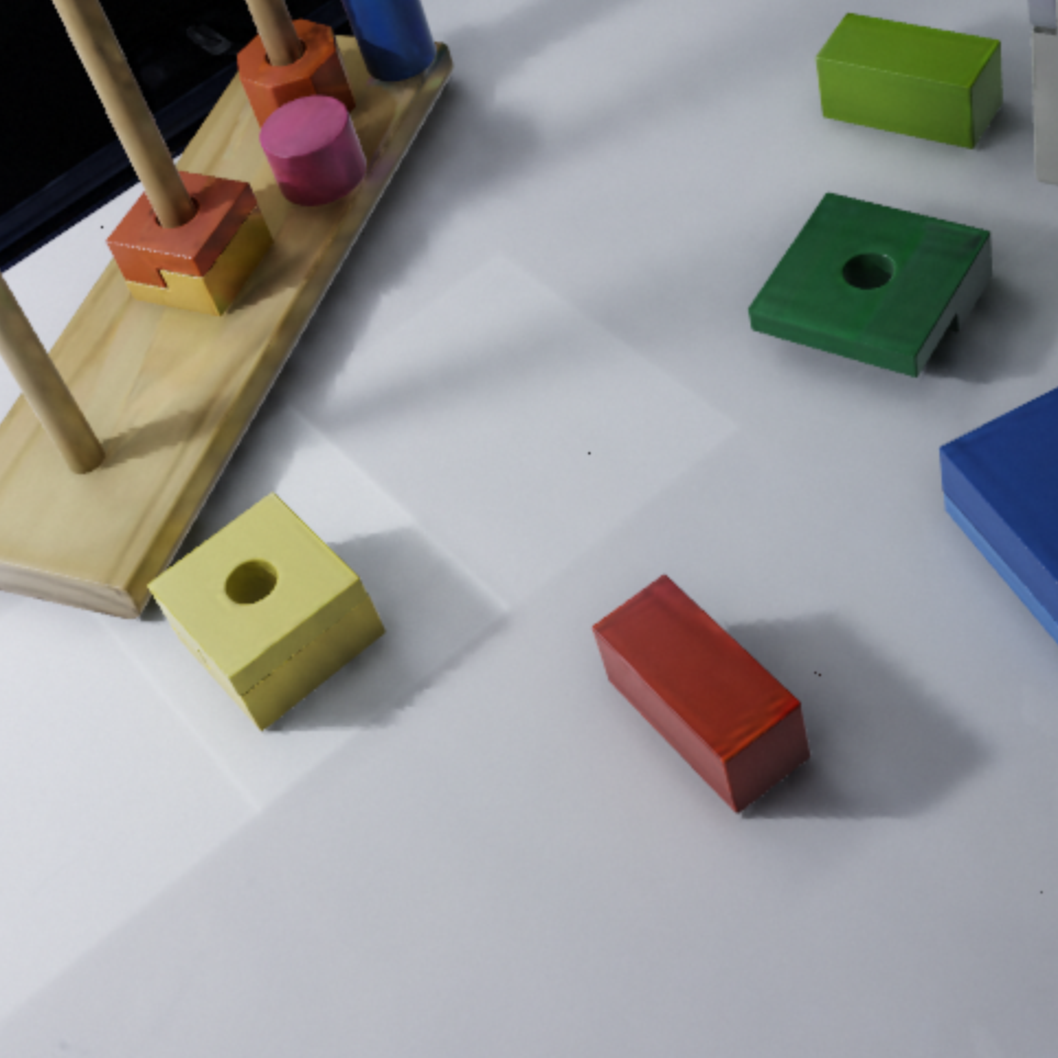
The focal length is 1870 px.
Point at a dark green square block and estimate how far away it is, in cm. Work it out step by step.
Location: (883, 271)
Opposite edges: (783, 256), (972, 310)
Size in pixels = sqrt((972 - 783)^2 + (310 - 256)^2) = 197 px
True size: about 6.4 cm
Distance = focal length * true size / size in pixels = 1870 * 6.4 / 197 = 60.8 cm
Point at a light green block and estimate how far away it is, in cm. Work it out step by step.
Location: (936, 88)
Opposite edges: (816, 64), (1002, 97)
Size in pixels = sqrt((1002 - 816)^2 + (97 - 64)^2) = 189 px
True size: about 6.8 cm
Distance = focal length * true size / size in pixels = 1870 * 6.8 / 189 = 67.3 cm
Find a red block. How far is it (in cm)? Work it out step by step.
Location: (663, 674)
Opposite edges: (621, 605), (785, 776)
Size in pixels = sqrt((785 - 621)^2 + (776 - 605)^2) = 237 px
True size: about 6.6 cm
Distance = focal length * true size / size in pixels = 1870 * 6.6 / 237 = 52.1 cm
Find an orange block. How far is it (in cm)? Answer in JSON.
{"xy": [137, 233], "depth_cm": 67.3}
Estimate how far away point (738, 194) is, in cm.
68.5
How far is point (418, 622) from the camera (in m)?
0.589
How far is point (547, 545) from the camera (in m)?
0.597
